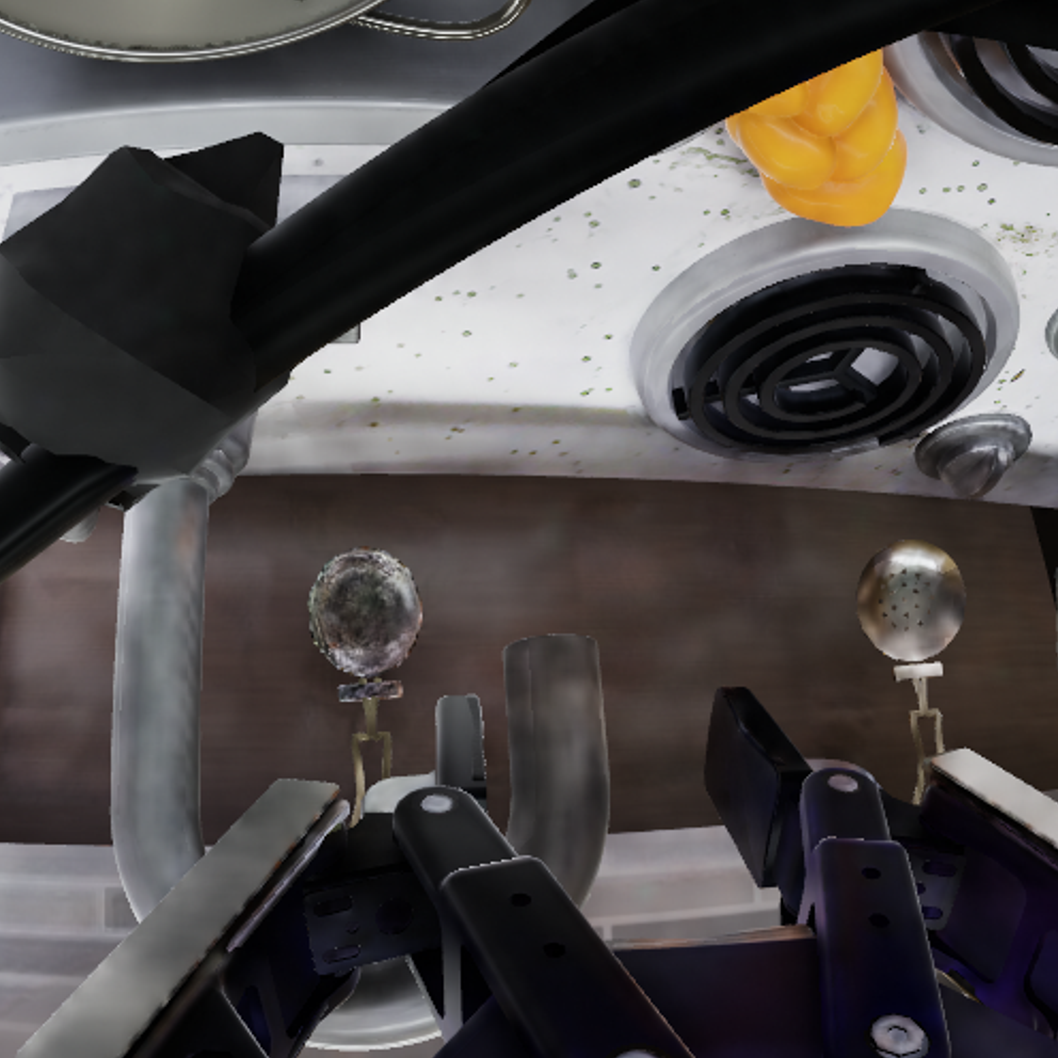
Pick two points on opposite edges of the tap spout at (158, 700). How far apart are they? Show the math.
True size ≈ 1.8 cm
Endpoints: (113, 700), (200, 700)
Apparent size = 200 − 113 = 87 px
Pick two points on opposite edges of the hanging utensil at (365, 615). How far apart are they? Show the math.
True size ≈ 4.0 cm
Endpoints: (365, 546), (365, 675)
Apparent size = 675 − 546 = 129 px
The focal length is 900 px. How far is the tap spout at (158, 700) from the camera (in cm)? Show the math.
Distance = focal length × true size / apparent size = 900 × 1.8 / 87 = 18.6 cm
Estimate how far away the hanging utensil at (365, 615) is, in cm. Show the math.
Distance = focal length × true size / apparent size = 900 × 4.0 / 129 = 27.9 cm
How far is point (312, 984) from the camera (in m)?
0.117
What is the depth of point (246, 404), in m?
0.039
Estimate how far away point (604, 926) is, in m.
0.285
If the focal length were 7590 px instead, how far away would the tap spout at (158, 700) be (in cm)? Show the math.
Distance = focal length × true size / apparent size = 7590 × 1.8 / 87 = 157.0 cm
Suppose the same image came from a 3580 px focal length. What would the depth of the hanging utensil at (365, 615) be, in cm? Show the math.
Distance = focal length × true size / apparent size = 3580 × 4.0 / 129 = 111.0 cm
